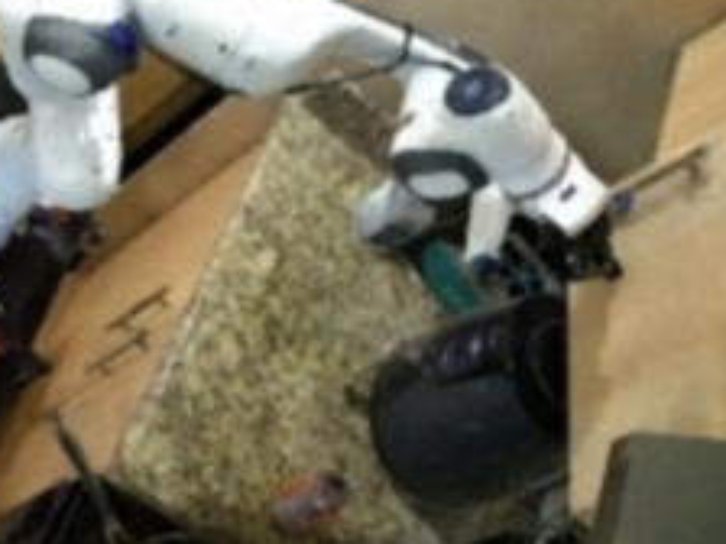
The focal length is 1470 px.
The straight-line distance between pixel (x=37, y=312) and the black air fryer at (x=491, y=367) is 0.67 metres.
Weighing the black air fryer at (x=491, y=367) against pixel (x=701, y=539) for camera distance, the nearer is pixel (x=701, y=539).
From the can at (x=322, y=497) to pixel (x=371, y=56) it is 0.71 metres.
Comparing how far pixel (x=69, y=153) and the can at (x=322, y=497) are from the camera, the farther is the can at (x=322, y=497).
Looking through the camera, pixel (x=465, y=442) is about 2.16 metres away.
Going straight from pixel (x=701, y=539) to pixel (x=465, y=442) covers 0.83 metres.
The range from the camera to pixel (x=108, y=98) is 1.81 metres.
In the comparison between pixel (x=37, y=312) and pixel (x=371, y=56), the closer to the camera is pixel (x=371, y=56).
